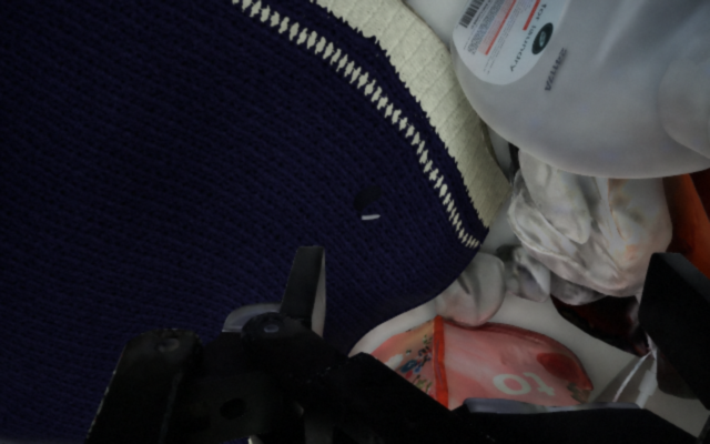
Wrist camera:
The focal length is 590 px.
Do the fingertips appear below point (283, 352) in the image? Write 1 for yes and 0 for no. 0.
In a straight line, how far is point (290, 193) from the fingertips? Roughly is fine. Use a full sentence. From the end effector fingertips to point (290, 193) it is 34 centimeters.
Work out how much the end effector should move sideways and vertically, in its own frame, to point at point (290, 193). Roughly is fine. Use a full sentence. To center point (290, 193) on the tool axis, the gripper moves 10 centimeters left and 9 centimeters down.
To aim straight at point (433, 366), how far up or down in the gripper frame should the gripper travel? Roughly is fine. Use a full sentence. In the end effector frame, the vertical misalignment between the approach axis and point (433, 366) is 24 centimeters down.
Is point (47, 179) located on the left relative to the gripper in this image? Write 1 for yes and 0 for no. 1
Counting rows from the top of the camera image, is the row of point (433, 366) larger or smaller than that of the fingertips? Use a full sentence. The row number is larger for point (433, 366).
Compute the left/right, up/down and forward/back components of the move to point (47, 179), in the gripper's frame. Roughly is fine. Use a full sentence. In the end effector's own frame, reaching point (47, 179) takes a move of 27 centimeters left, 7 centimeters down and 26 centimeters forward.
